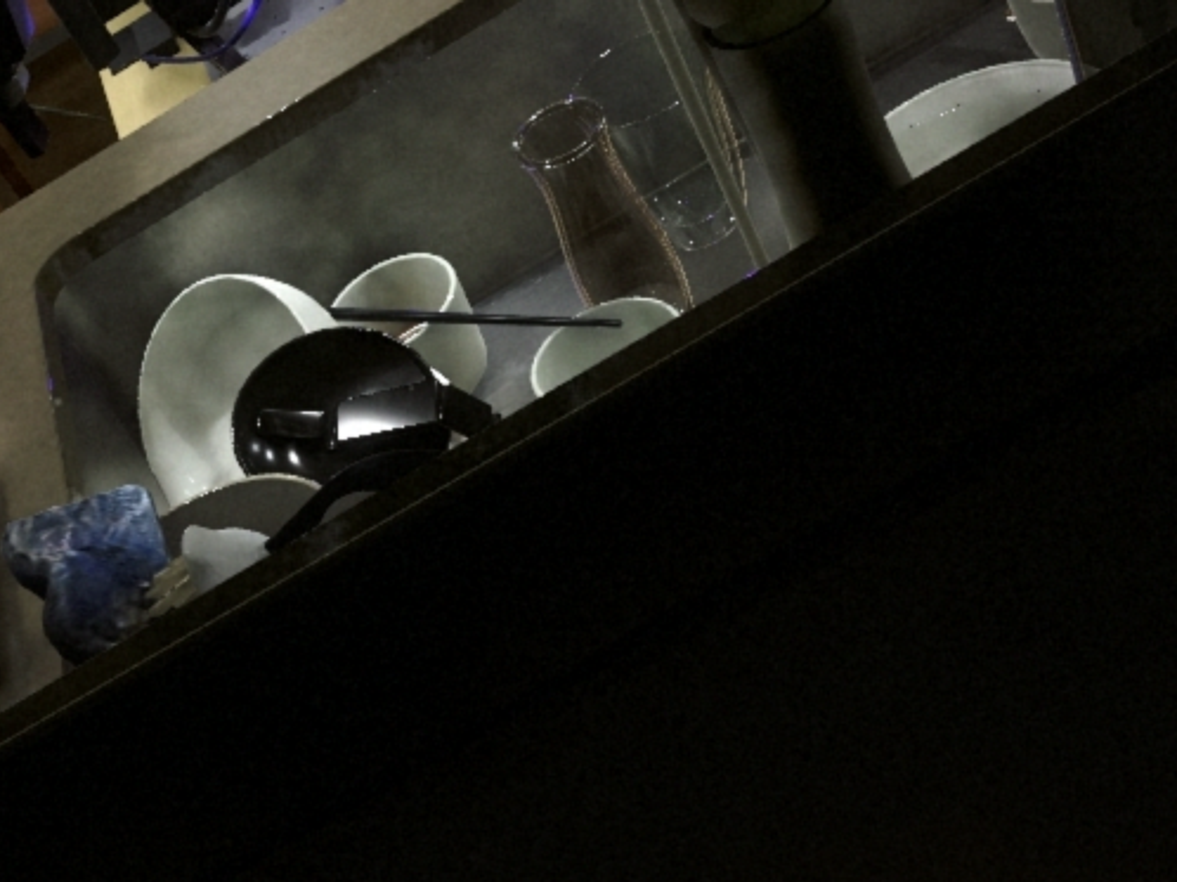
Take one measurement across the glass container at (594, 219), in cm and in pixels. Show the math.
Physical size ≈ 5.0 cm
Endpoints: (560, 237), (640, 197)
Size in the image = √((640 − 560)² + (237 − 197)²) = 89 px
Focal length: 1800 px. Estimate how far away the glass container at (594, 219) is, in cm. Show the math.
Distance from the camera = focal length × physical size / size in the image = 1800 × 5.0 / 89 = 101.1 cm
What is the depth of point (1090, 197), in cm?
57.7
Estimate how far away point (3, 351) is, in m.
1.044
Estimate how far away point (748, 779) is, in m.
0.692
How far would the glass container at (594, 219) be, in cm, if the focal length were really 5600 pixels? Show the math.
Distance from the camera = focal length × physical size / size in the image = 5600 × 5.0 / 89 = 314.6 cm
